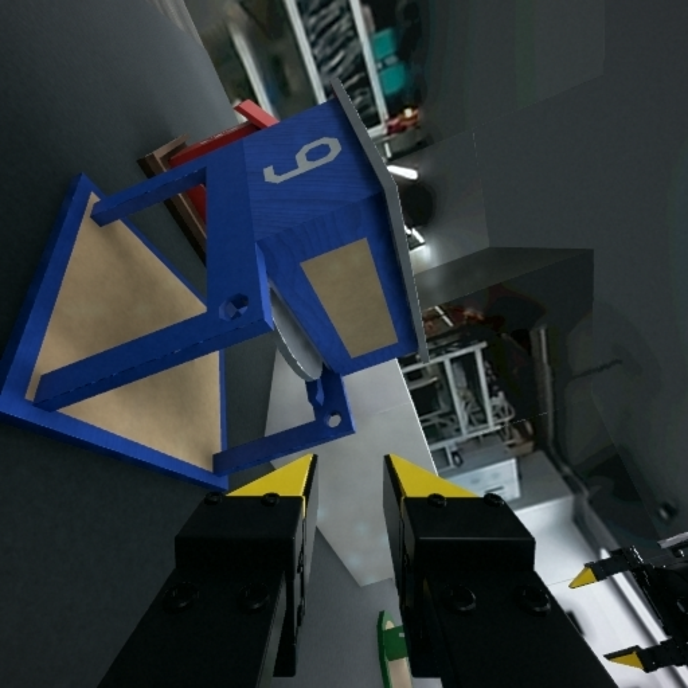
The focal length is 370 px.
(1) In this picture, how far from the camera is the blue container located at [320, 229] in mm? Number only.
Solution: 153
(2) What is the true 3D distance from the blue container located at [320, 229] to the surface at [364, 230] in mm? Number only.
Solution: 20
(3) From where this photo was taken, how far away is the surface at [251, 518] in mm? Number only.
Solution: 69
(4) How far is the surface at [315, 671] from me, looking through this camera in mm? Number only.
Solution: 293
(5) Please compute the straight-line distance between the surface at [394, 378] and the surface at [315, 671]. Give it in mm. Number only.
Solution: 249
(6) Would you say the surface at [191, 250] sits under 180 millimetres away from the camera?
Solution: No.
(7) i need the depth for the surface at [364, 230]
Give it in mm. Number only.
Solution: 159
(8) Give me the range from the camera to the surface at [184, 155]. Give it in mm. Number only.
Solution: 334
